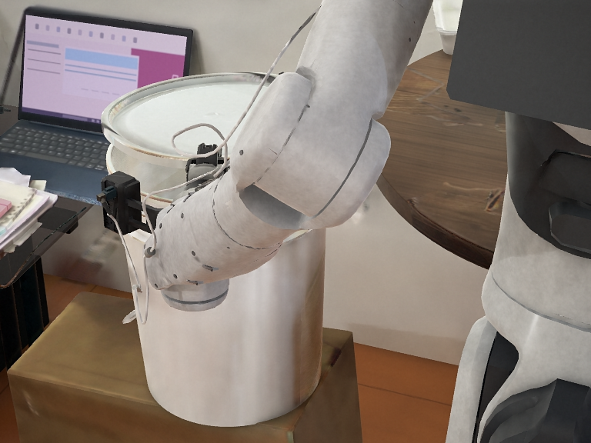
Q1. Length of the straight line joining the spot at pixel 325,6 and the paper sheet located at 29,208, in m? Answer in JSON.
A1. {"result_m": 1.26}

Q2. Please compare the paper sheet located at 29,208 and the spot at pixel 235,419 and say which is nearer to the camera. Answer in JSON.
A2. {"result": "spot at pixel 235,419"}

Q3. Judging from the image, how far is the spot at pixel 111,112 from the spot at pixel 104,52, in m? Answer in JSON.
A3. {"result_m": 0.86}

Q4. How far off is the spot at pixel 235,419 from the spot at pixel 306,77, in m? Answer in JSON.
A4. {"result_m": 0.83}

